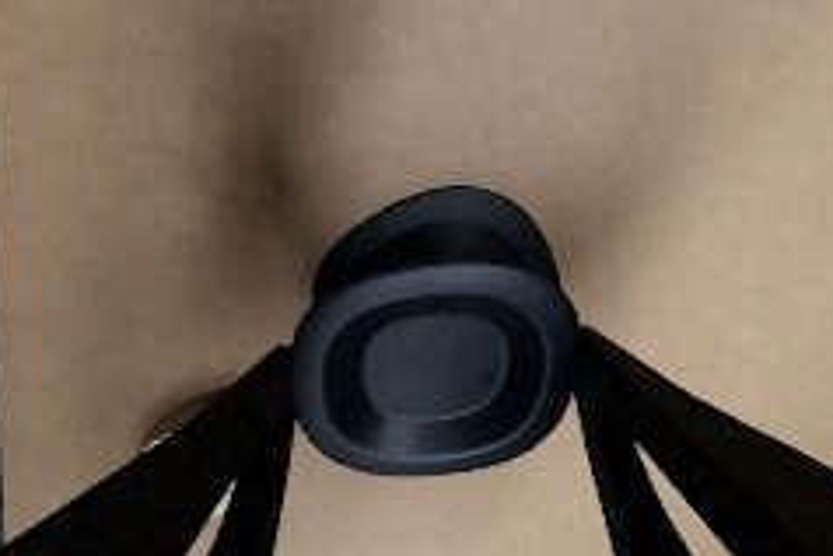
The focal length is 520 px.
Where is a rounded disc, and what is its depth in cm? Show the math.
Pixel: (414, 326)
Opposite edges: (291, 367), (577, 367)
Apparent size = 577 − 291 = 286 px
True size ≈ 6.0 cm
Depth = focal length × true size / apparent size = 520 × 6.0 / 286 = 10.9 cm
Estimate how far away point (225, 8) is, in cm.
9.8
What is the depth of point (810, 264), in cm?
13.3
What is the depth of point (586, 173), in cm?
11.7
